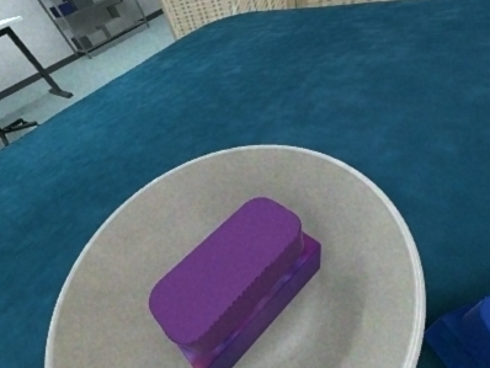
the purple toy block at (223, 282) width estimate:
5.4 cm
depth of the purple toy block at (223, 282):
7.9 cm
